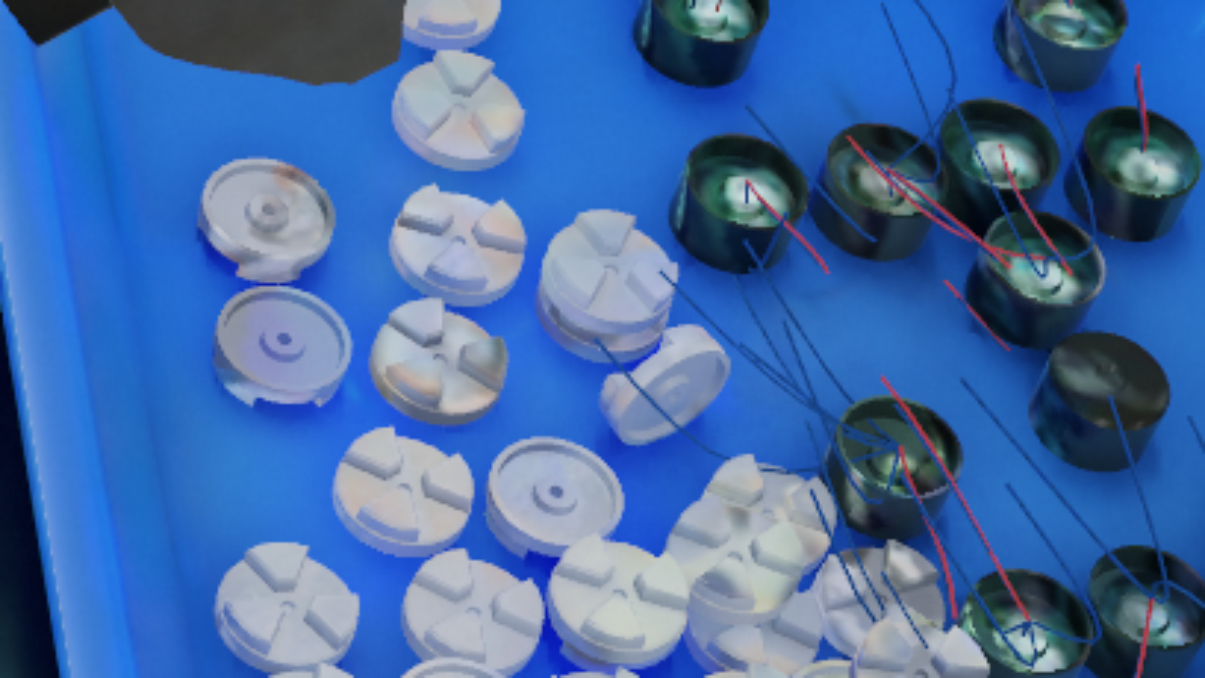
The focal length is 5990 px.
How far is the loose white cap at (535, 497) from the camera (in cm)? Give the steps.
True size: about 2.1 cm
Edge pixels: (486, 501), (621, 491)
Apparent size = sqrt((621 - 486)^2 + (501 - 491)^2) = 135 px
Distance from the camera = focal length * true size / apparent size = 5990 * 2.1 / 135 = 93.2 cm
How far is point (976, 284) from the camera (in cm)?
91.8
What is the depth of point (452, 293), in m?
0.89
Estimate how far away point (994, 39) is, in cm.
96.0
